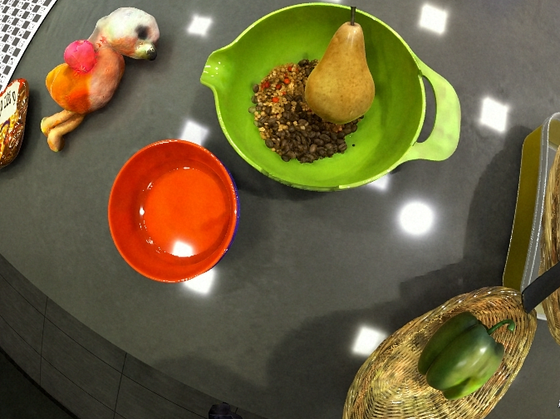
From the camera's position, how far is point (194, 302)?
32.8cm

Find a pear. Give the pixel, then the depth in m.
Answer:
(332, 93), 0.251 m

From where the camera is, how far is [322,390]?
308 millimetres

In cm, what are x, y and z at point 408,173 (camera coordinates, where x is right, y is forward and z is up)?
(14.3, 31.4, 3.9)

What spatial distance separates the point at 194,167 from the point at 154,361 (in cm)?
24.7

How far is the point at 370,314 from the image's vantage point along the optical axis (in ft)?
1.013

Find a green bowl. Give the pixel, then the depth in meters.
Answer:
(397, 73), 0.269 meters

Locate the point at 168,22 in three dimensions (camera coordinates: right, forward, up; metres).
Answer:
(-0.163, 0.357, 0.267)

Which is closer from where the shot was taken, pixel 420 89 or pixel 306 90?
pixel 420 89

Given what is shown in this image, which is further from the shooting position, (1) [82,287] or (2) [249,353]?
(1) [82,287]

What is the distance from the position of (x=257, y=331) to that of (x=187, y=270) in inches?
4.14

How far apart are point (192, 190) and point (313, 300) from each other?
17.7 cm

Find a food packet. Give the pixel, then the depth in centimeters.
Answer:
(2, 146), 33.0 centimeters

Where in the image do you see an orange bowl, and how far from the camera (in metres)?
[169, 192], 0.319 metres

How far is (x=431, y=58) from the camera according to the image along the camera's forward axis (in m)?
0.319

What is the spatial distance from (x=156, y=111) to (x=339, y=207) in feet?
0.828

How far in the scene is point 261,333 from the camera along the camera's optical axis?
1.046 ft

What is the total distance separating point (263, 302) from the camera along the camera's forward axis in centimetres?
32.1

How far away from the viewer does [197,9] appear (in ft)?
1.162

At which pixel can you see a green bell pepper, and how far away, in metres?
(464, 354), 0.226 metres

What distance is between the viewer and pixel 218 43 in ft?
1.137
